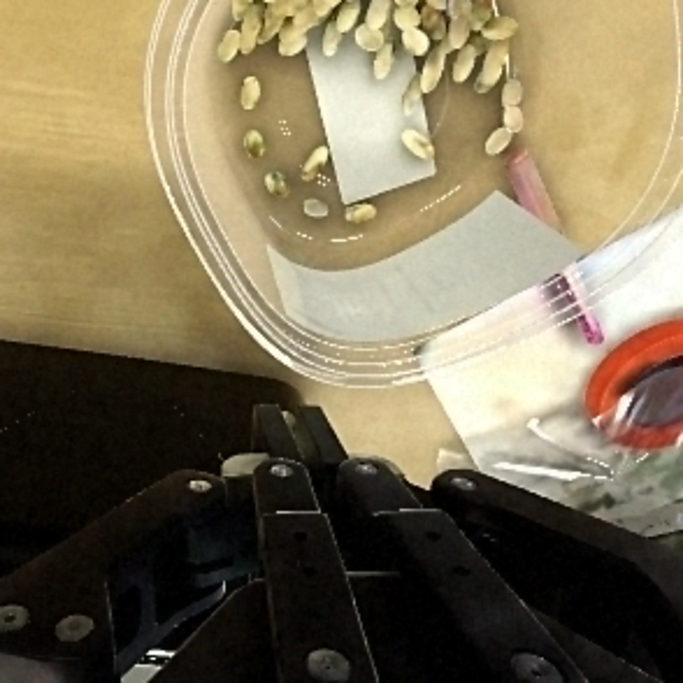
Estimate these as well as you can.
How far is the spot at pixel (198,535) from me, looking through this camera? I need it in m. Answer: About 0.113 m
Tell me the distance between the camera and the spot at pixel (549,644). I need it in m. Answer: About 0.083 m
Is the spot at pixel (581,570) nearer than 0.2 m to the camera or not? Yes or no? Answer: Yes
Which is further into the scene, the spot at pixel (351,210) or the spot at pixel (667,324)? Answer: The spot at pixel (667,324)
Say which is nearer to the lens: the spot at pixel (45,112) or the spot at pixel (386,500). Answer: The spot at pixel (386,500)
Let me check the distance from the spot at pixel (386,500) to the spot at pixel (549,644). I need it in m. Answer: About 0.041 m
